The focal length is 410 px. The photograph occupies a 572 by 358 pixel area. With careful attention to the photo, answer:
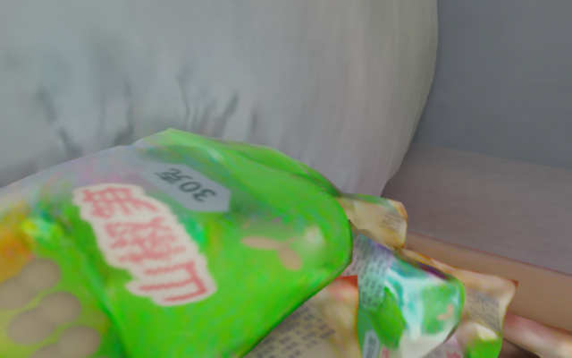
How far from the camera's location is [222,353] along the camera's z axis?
0.119 meters

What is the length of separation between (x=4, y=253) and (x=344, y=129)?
80.7 centimetres

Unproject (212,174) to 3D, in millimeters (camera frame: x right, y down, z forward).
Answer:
(-27, -2, 150)

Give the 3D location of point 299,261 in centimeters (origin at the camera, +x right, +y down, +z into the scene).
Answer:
(0.4, 2.4, 12.1)

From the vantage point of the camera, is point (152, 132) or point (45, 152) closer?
point (45, 152)

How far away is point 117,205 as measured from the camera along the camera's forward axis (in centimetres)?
12.4

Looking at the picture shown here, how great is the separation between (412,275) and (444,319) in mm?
27

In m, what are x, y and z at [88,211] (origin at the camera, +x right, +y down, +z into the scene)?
(-0.058, 0.010, 0.122)

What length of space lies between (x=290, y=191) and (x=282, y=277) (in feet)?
0.122

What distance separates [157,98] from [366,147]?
2.482 ft

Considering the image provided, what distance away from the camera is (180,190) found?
137 millimetres

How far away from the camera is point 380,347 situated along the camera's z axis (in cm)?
18.8

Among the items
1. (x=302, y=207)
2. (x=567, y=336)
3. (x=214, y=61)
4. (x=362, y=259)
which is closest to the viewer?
(x=302, y=207)

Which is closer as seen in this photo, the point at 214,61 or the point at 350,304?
the point at 350,304

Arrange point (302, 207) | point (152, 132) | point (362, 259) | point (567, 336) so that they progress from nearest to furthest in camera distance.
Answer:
point (302, 207), point (362, 259), point (567, 336), point (152, 132)

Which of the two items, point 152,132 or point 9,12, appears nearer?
point 9,12

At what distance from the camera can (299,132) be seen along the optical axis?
25.03 inches

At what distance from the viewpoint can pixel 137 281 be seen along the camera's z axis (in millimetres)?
119

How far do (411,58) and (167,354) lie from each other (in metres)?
1.480

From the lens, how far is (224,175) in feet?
0.494

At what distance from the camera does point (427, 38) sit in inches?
64.72

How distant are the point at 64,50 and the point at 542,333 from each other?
1.184 ft

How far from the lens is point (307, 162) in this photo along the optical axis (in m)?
0.693
